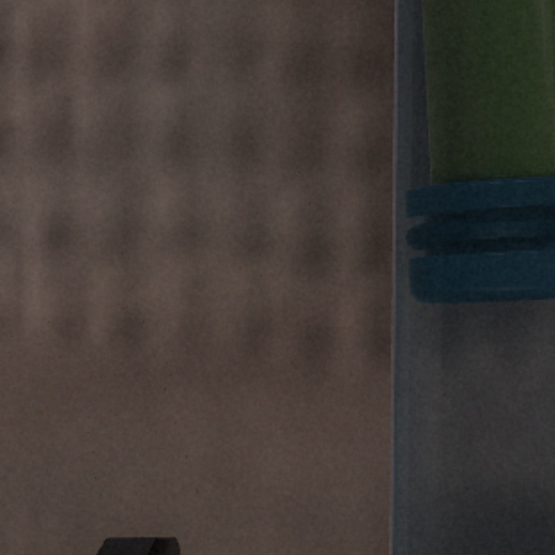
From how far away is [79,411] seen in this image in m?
0.198

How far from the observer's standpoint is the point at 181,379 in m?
0.197

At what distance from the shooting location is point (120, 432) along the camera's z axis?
19.8 cm

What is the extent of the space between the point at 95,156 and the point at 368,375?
4.5 centimetres

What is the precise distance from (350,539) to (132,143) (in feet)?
0.190

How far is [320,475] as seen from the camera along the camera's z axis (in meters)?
0.195

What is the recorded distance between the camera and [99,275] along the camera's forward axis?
19.8 cm

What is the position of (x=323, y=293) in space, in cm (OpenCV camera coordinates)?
(0.6, 0.2, 19.5)

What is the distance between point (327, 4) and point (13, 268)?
0.172ft

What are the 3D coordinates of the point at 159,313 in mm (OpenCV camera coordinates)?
(-15, 5, 197)

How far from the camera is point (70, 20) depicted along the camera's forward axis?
0.199 m

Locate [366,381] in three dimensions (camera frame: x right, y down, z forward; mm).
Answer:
(11, 13, 194)

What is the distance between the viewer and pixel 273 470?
0.195 meters

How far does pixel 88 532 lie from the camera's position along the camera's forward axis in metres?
0.198

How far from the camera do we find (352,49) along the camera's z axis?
0.638 ft
